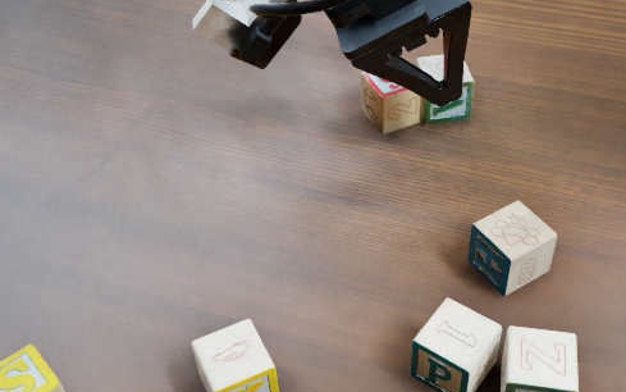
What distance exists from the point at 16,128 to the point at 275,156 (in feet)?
0.580

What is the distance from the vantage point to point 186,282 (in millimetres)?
441

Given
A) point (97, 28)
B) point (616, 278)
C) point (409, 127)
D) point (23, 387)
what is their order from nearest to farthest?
point (23, 387)
point (616, 278)
point (409, 127)
point (97, 28)

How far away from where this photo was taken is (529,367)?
36.0 centimetres

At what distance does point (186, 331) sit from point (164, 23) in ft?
0.932

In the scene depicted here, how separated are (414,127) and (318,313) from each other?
15.4 cm

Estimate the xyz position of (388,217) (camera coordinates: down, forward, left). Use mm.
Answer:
(12, 466, -42)

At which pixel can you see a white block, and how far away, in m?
[464,345], 0.369 m

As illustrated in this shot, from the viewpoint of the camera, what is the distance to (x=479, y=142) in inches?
19.90

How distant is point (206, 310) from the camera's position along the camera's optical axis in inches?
16.80

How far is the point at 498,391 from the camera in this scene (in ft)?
1.264

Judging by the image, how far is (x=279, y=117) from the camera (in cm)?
53.3

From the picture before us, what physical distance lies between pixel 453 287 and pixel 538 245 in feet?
0.161

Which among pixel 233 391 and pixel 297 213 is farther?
pixel 297 213

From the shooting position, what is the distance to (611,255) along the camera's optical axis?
43.8 centimetres

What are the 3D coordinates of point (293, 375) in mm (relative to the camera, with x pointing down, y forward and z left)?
(86, 397, 9)

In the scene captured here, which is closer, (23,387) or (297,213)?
(23,387)

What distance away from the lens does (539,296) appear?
1.385 feet
